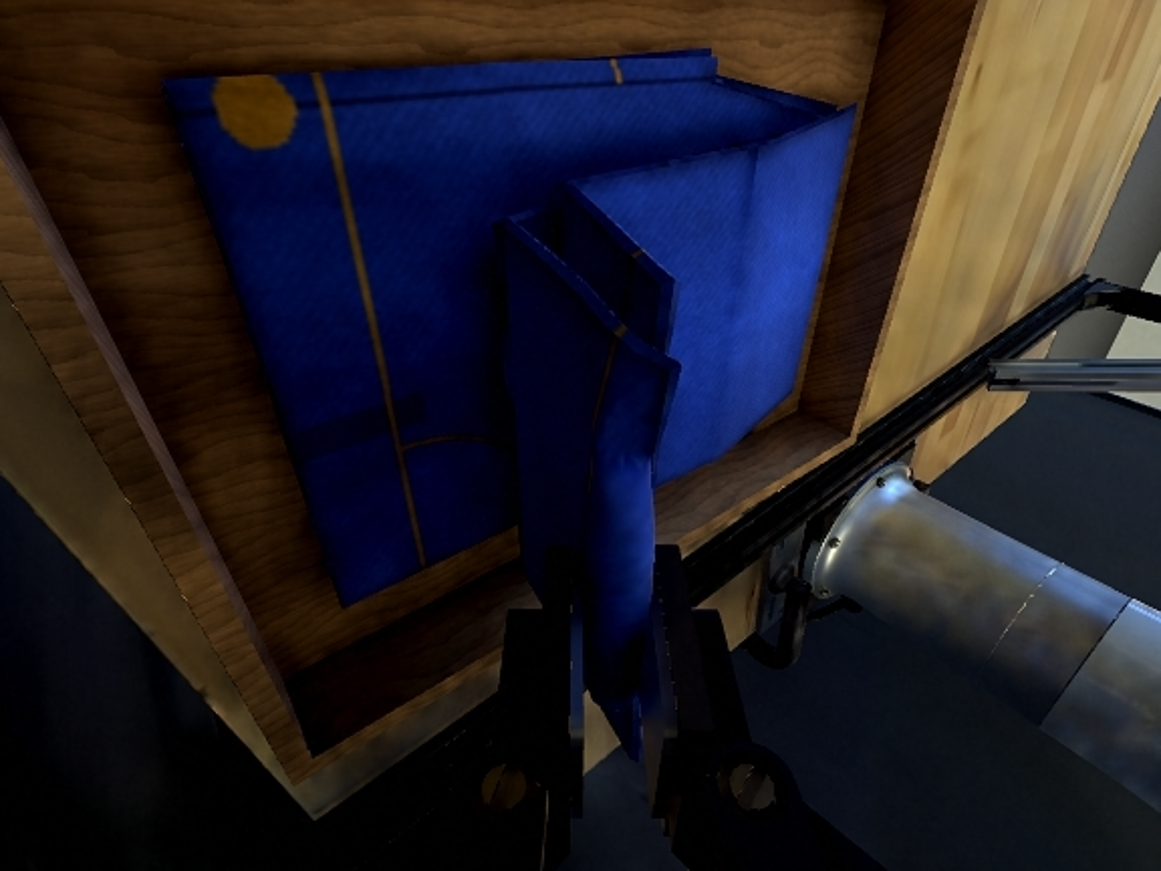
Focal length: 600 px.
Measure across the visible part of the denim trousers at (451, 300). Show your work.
Physical span ≈ 17.6 cm
Edge pixels: (339, 602), (542, 60)
Apparent span = √((542 - 339)² + (602 - 60)²) = 579 px
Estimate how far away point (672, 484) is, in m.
0.300
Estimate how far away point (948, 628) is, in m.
0.385
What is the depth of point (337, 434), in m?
0.174
